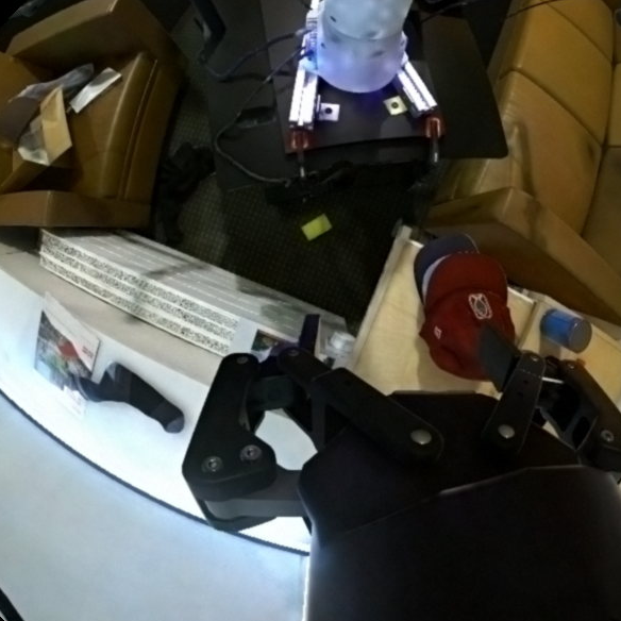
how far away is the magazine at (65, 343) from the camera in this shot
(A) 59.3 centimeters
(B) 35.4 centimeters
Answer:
(A) 59.3 centimeters
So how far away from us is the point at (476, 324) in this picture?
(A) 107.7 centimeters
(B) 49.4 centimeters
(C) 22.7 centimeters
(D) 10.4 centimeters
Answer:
(B) 49.4 centimeters
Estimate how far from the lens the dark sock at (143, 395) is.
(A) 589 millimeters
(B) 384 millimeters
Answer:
(A) 589 millimeters
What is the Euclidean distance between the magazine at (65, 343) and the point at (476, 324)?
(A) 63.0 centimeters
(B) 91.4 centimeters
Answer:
(B) 91.4 centimeters
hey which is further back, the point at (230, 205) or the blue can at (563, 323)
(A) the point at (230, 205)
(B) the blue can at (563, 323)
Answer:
(A) the point at (230, 205)
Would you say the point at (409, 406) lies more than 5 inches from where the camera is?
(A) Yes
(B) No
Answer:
(B) No
